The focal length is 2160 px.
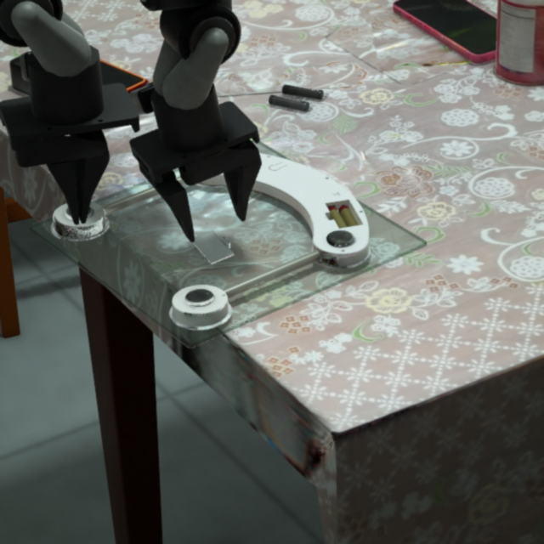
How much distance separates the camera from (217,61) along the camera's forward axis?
1831 millimetres

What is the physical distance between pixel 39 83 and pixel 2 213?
1533mm

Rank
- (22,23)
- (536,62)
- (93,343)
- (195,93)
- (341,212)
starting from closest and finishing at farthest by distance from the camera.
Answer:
1. (22,23)
2. (195,93)
3. (341,212)
4. (536,62)
5. (93,343)

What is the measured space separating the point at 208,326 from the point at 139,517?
2.918 feet

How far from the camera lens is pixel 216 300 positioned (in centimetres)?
186.9

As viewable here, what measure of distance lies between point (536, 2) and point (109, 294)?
0.636 meters

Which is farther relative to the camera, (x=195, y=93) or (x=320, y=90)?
(x=320, y=90)

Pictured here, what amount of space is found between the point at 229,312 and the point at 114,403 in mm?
747

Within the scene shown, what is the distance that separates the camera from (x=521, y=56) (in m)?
2.223

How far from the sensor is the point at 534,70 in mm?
2228

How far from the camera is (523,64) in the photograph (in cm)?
222.7

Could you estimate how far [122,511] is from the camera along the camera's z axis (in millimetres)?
2694

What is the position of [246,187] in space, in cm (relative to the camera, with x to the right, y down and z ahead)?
(-2.3, -7.5, 192.4)

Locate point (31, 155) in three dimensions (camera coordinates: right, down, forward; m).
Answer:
(-0.187, -0.090, 1.672)

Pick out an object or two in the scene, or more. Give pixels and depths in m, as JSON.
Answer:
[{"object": "black battery", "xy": [301, 104], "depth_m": 2.203}, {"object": "flat rectangular plate", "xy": [212, 252], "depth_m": 1.961}]

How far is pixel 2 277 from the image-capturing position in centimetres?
323.1

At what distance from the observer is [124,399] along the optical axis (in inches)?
102.31

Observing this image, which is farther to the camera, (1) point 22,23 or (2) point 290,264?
(2) point 290,264
